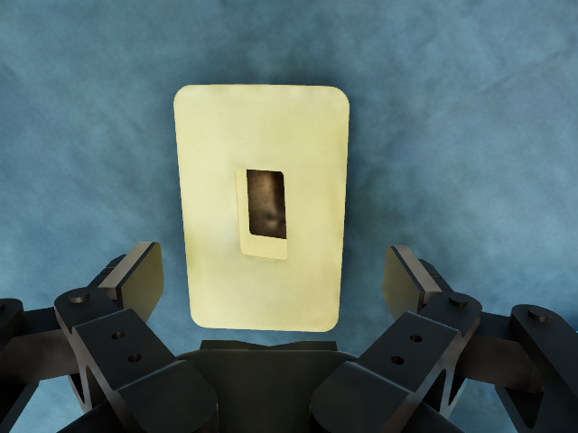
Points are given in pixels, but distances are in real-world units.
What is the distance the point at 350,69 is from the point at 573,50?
95 mm

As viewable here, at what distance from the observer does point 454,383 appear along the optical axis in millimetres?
104

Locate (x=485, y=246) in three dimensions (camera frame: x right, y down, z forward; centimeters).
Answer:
(9.9, 1.5, 19.8)

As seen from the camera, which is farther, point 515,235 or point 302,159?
point 515,235

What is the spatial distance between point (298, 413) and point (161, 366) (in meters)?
0.026

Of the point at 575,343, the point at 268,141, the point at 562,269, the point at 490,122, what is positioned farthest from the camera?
the point at 562,269

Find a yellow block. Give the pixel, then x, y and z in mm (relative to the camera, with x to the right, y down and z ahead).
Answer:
[247,249], at (-19, 15, 179)

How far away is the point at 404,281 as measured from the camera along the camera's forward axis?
5.02 inches

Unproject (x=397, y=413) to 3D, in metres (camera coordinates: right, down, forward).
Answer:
(0.017, 0.031, 0.062)

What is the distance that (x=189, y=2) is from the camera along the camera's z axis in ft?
0.552

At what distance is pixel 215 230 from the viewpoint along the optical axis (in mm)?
170

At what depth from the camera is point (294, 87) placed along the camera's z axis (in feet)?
0.495

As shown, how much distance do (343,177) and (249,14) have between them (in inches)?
3.19

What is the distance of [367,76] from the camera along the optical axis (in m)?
0.175

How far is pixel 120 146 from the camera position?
0.619 ft

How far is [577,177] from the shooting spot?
0.186 m

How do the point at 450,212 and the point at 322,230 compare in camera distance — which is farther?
the point at 450,212

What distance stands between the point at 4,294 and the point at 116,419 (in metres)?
0.195
